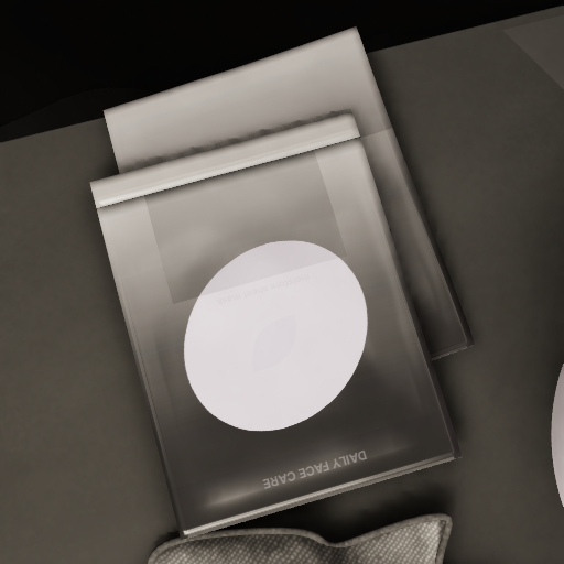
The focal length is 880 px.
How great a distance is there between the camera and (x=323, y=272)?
0.396 meters

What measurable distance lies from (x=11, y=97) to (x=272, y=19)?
1.099ft

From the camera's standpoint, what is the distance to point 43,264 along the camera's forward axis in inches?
16.26

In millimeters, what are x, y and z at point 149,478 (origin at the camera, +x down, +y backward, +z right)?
(88, -393, -59)

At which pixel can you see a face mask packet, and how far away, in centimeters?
[224,270], 39.6 centimeters

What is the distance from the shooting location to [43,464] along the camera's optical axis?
15.51 inches

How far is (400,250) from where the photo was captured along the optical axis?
1.336 ft

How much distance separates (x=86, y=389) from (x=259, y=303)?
89 mm

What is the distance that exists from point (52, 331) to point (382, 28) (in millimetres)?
864

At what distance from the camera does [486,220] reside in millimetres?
418

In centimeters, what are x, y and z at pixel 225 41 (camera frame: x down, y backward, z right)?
(-29.7, -108.1, -7.0)

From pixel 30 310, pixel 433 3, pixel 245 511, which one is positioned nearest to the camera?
pixel 245 511

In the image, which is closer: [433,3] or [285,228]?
[285,228]

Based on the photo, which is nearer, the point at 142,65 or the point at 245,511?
the point at 245,511

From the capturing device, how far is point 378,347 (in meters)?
0.390

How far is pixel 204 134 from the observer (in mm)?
417

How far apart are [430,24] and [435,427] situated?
0.907m

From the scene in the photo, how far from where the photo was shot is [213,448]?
381 mm
